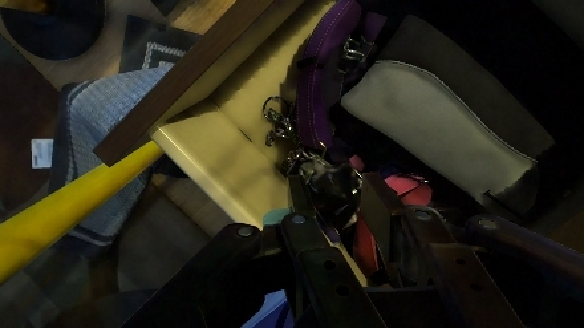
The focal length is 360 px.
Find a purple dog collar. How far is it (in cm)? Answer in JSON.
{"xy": [311, 104], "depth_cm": 33.8}
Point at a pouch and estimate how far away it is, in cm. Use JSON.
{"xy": [461, 86], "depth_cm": 31.4}
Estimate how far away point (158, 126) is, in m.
0.246
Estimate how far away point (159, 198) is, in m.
1.270
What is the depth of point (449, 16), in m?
0.311
